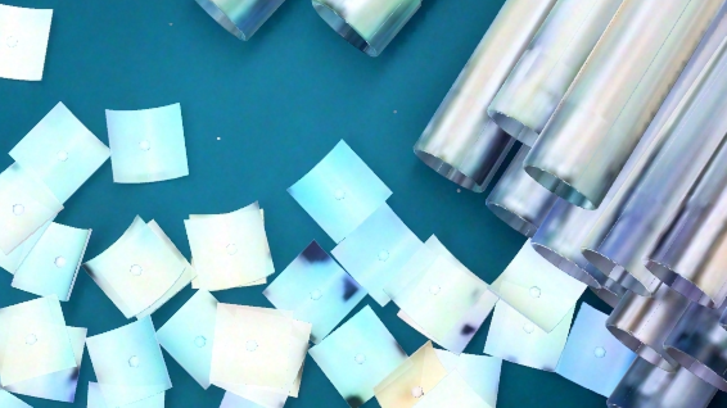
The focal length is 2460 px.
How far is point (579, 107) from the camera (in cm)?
43.5
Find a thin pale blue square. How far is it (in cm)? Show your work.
Pixel: (320, 277)
Opposite edges: (287, 266), (342, 319)
Size in pixels = √((342 − 287)² + (319 − 266)²) = 76 px
Actual size ≈ 1.5 cm
Depth = focal length × actual size / size in pixels = 2460 × 1.5 / 76 = 48.6 cm
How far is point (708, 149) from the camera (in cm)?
43.2
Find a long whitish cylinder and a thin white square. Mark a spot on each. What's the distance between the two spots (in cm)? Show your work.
Long whitish cylinder: at (624, 103), depth ≈ 43.4 cm
Thin white square: at (16, 42), depth ≈ 47.8 cm
Offset in the image plane ≈ 11.2 cm
Depth offset = 47.8 − 43.4 = 4.4 cm
Total distance = √(offset in the image plane² + depth offset²) = √(11.2² + 4.4²) = 12.0 cm
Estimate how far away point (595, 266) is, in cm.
44.2
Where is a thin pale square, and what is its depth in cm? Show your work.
Pixel: (131, 148)
Opposite edges: (109, 148), (184, 139)
Size in pixels = √((184 − 109)² + (148 − 139)²) = 76 px
Actual size ≈ 1.5 cm
Depth = focal length × actual size / size in pixels = 2460 × 1.5 / 76 = 48.6 cm
